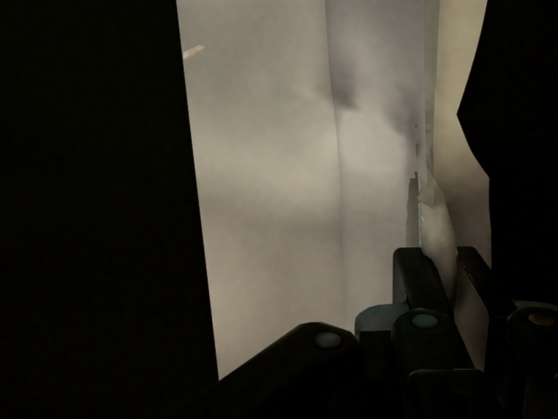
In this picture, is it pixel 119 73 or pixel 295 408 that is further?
pixel 119 73

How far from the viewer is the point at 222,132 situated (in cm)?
19.2

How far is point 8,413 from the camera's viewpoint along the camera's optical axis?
226 millimetres

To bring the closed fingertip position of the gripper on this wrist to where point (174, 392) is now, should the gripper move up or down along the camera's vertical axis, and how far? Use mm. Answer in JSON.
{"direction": "down", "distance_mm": 42}

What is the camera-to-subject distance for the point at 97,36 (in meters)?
0.187

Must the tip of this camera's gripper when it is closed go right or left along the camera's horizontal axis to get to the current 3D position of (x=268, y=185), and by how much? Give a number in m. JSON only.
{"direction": "left", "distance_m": 0.042}

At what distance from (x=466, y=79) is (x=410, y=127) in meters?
0.037

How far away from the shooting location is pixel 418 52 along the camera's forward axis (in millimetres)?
152

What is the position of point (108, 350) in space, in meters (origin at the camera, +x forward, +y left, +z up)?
(0.218, 0.056, -0.046)

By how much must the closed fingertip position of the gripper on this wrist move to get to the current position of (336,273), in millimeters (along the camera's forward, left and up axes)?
(34, 21, -1)

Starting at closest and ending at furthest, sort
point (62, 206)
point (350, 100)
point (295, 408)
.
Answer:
point (295, 408)
point (350, 100)
point (62, 206)

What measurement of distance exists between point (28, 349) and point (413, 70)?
151 millimetres

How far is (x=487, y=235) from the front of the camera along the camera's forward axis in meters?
0.200

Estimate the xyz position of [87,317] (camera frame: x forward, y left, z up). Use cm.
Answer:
(21.4, 6.2, -3.5)

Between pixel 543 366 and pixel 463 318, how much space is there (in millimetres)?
42

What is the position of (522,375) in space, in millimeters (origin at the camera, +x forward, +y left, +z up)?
(122, -44, -30)

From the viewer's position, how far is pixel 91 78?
0.626 ft

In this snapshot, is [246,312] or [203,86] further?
[246,312]

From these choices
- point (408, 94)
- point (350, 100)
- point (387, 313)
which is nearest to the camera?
point (387, 313)

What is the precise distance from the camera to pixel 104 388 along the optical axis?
0.730 ft

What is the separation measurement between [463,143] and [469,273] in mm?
56

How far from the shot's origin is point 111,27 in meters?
0.186

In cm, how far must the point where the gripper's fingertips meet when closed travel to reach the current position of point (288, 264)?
5.0

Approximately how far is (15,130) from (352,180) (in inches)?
3.91

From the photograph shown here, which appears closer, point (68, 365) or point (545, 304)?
point (545, 304)

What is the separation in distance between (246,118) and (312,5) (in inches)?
1.42

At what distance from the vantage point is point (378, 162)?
17.7 centimetres
